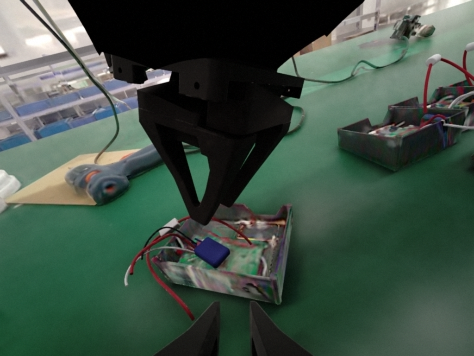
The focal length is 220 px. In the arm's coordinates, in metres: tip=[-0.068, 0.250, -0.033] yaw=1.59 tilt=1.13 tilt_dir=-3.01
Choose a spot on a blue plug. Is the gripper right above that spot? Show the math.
Blue plug: pixel (209, 246)
Going straight down, the gripper lands at: (251, 348)
Offset right in the image ≈ -0.027 m
Offset up in the image ≈ 0.063 m
Image right, in the arm's axes = (cos(yaw), sin(yaw)) = (cos(1.59), sin(1.59)) = (-0.019, 1.000)
Image up, in the arm's axes = (-sin(yaw), cos(yaw)) = (-1.000, -0.019)
Move = offset right × image right + offset up × image up = -0.027 × (-0.019, 1.000) + 0.063 × (-1.000, -0.019) = (-0.062, -0.028) m
Goal = tip + move = (-0.068, 0.250) + (-0.062, -0.028) = (-0.130, 0.222) m
Length of the move = √((-0.062)² + (-0.028)²) = 0.068 m
Lined up (within 0.02 m)? 0.068 ≥ 0.02, so no
